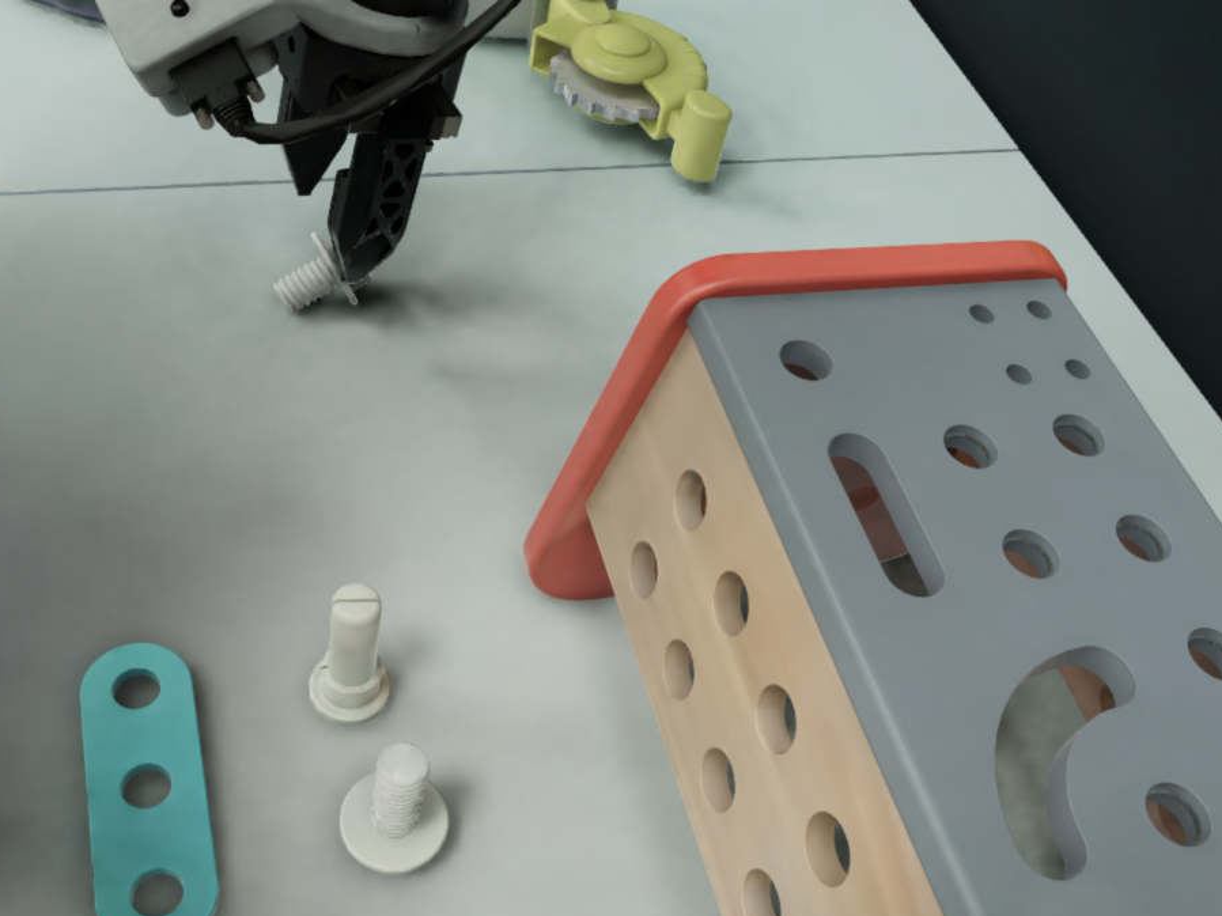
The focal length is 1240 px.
[request] How broad is the long white bolt at x=411, y=817, in mm?
[reply] 34 millimeters.
[request] Give me the depth of the teal strip. I need it in mm.
[reply] 396 millimeters.
